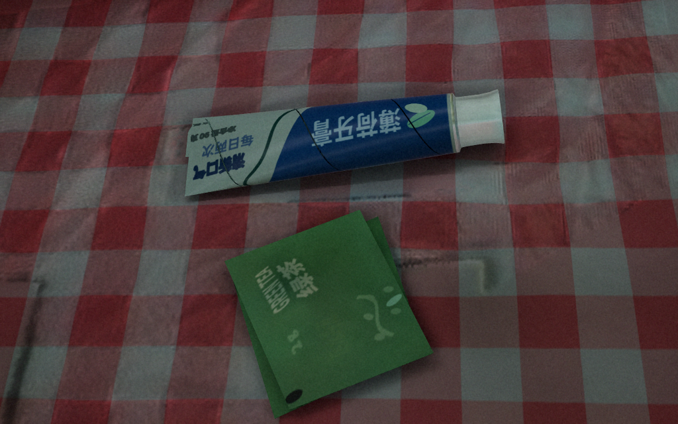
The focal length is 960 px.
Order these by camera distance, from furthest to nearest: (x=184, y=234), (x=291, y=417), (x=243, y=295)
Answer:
1. (x=184, y=234)
2. (x=243, y=295)
3. (x=291, y=417)

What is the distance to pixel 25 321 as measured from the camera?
545mm

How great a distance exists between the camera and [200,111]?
2.010 feet

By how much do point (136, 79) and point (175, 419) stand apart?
243mm

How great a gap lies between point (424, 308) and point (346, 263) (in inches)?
1.94

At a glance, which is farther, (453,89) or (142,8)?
(142,8)

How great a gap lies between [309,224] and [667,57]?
0.245 metres

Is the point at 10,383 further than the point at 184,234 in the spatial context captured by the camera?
No

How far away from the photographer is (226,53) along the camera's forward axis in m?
0.637

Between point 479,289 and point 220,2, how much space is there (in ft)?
0.935

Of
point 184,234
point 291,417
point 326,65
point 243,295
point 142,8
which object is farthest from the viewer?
point 142,8

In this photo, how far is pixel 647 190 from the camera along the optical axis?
1.771 ft

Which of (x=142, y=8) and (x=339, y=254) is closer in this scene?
(x=339, y=254)

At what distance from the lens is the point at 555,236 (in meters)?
0.531

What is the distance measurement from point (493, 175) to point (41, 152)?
28.6 cm

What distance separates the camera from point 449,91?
1.956ft

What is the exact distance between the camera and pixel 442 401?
0.488m

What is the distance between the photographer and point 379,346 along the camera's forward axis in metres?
0.499

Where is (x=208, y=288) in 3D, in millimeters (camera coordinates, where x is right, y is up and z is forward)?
(-74, -43, 541)

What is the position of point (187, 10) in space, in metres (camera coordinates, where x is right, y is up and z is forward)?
(-0.105, 0.140, 0.663)

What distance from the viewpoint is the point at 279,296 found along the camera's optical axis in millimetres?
521

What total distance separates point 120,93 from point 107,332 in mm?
175

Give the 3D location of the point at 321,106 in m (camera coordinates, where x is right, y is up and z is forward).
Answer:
(-0.011, 0.064, 0.577)
